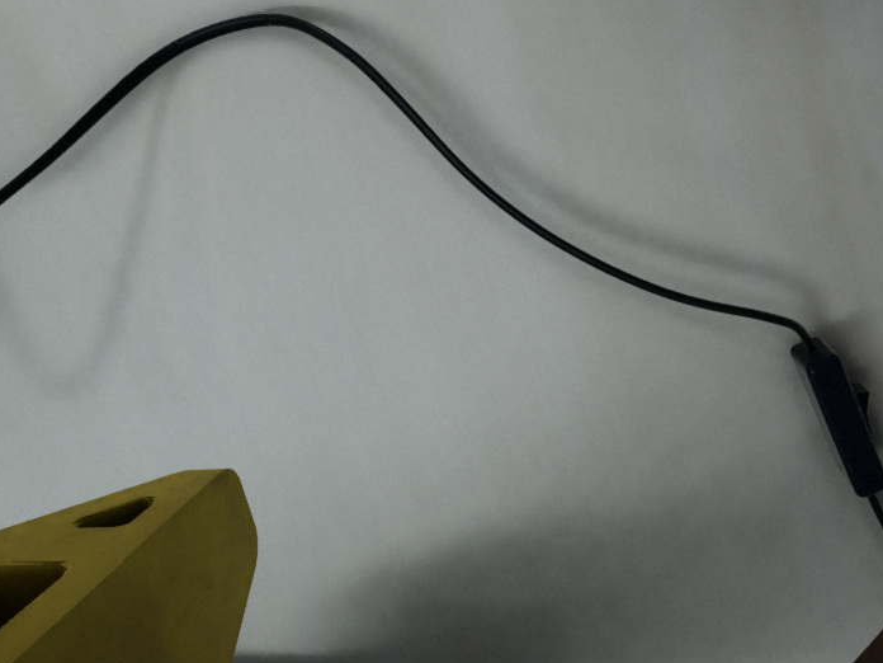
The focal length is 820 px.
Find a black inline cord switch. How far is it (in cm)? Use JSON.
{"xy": [835, 399], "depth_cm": 30.4}
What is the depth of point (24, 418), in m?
0.330
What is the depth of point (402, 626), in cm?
35.4
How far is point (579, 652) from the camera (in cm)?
35.7
